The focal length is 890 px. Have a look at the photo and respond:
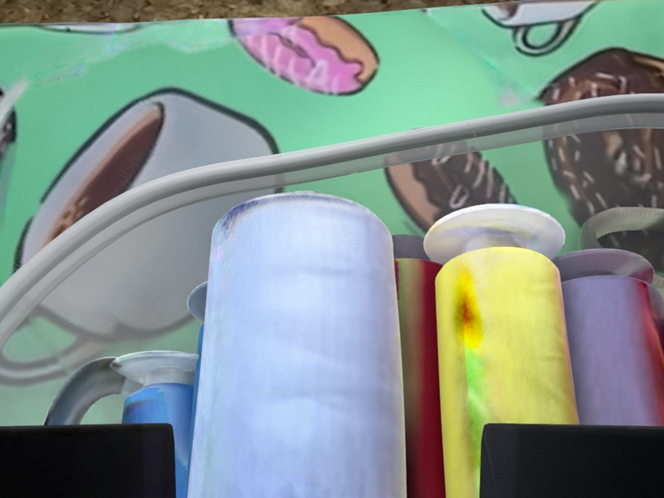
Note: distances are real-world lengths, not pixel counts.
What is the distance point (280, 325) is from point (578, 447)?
6.3 centimetres

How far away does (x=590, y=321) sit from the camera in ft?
0.457

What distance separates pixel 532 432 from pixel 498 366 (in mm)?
56

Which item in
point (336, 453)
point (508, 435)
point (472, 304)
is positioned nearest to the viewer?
point (508, 435)

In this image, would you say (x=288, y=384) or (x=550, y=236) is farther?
(x=550, y=236)

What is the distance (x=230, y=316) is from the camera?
0.125 meters

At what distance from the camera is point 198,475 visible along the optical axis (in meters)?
0.116

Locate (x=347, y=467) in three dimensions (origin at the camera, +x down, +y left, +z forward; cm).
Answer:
(2.7, -0.2, 11.0)

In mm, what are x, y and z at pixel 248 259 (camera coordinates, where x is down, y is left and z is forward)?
(1, 12, 128)

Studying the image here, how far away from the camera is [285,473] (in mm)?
109

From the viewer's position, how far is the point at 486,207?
139mm

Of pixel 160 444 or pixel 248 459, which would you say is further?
pixel 248 459

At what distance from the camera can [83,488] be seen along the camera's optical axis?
6.0 cm

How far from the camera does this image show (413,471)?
130 millimetres

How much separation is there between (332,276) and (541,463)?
57 millimetres

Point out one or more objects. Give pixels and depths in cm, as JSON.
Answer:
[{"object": "white thread spool", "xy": [314, 335], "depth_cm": 11.8}]

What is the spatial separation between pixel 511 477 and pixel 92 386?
9.1 centimetres

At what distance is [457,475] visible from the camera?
0.125 meters
